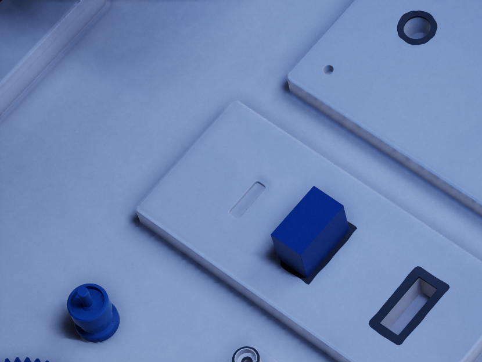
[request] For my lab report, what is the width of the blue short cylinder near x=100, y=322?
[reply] ~1.3 centimetres
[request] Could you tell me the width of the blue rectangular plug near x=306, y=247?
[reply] ~2.6 centimetres
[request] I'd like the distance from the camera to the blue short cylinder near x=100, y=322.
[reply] ~65.0 centimetres
